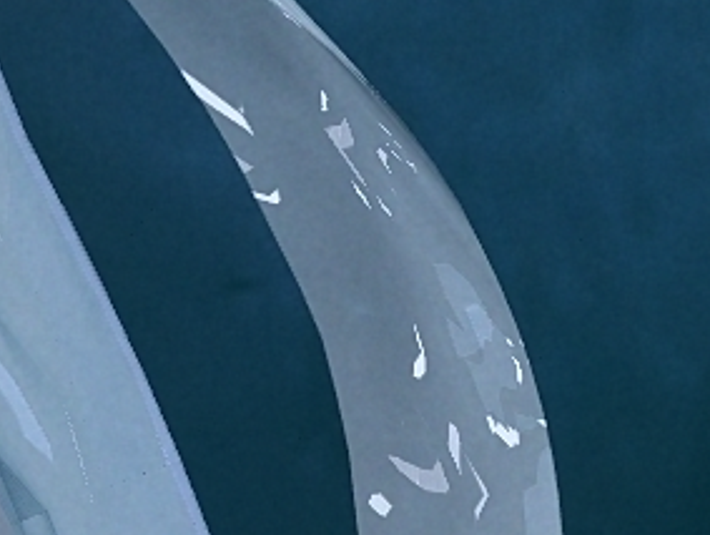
> What's the z-distance of pixel [136, 174] from the camera, in centimetres?
20.2
> I want to know how far pixel [646, 189] is from the camera. Use centimetres.
18.8
> What's the depth to pixel [232, 393], in centimetres?
19.8
> Find the real distance, not the image one, between pixel [159, 61] and pixel [289, 393]. Use centimetres.
6.6
> Estimate depth: pixel [159, 61]. Use centimetres.
20.2
> Along the viewing direction, how far away is pixel [186, 202], in centimetres?
20.0
> how far away is pixel [400, 56] from the camera in this shot
Use centimetres.
19.5
> What's the z-distance of pixel [289, 393] from the camera, in centimetres?
19.6
